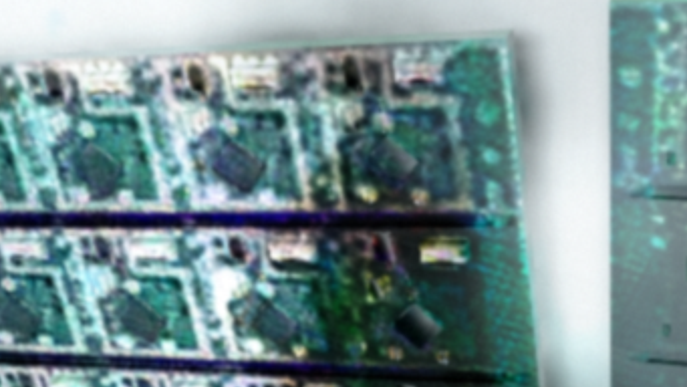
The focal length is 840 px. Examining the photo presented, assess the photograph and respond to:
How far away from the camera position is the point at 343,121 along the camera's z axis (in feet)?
0.336

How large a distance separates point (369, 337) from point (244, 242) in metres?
0.021

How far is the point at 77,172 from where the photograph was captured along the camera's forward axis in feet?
0.397

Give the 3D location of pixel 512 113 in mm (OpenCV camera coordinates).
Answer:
(19, -9, 94)

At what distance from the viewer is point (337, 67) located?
0.329 feet

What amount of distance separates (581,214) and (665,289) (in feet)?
0.045

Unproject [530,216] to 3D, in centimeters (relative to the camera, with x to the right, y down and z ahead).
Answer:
(2.4, 0.3, 10.3)

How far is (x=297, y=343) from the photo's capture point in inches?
4.72

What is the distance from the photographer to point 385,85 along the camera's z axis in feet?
0.324

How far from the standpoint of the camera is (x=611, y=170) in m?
0.095

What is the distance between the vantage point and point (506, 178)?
9.8 cm

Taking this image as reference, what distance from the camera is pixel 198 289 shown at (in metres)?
0.122

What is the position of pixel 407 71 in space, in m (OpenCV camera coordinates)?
(0.007, -0.014, 0.096)

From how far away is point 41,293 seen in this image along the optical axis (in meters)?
0.133
